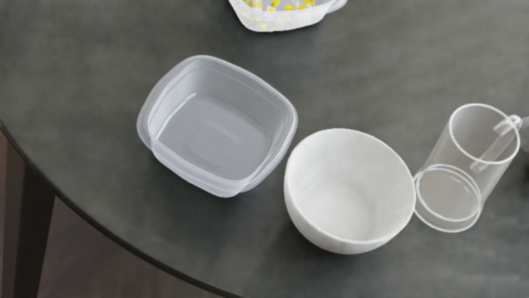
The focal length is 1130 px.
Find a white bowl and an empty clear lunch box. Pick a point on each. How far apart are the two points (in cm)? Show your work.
White bowl: pixel (334, 179), depth: about 142.5 cm
Empty clear lunch box: pixel (191, 134), depth: about 143.2 cm
Difference in the image plane: about 19.0 cm
Depth difference = 143.2 - 142.5 = 0.7 cm
Total distance = sqrt(difference in the image plane^2 + depth difference^2) = sqrt(19.0^2 + 0.7^2) = 19.0 cm
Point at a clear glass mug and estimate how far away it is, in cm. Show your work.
Pixel: (452, 188)
Edge pixels: (429, 225), (497, 109)
Apparent span = sqrt((497 - 429)^2 + (225 - 109)^2) = 134 px
Real span: about 17.2 cm
Depth = focal length * real span / apparent span = 1130 * 17.2 / 134 = 145.0 cm
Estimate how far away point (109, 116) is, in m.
1.425
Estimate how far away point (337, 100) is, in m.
1.512
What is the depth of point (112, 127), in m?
1.416
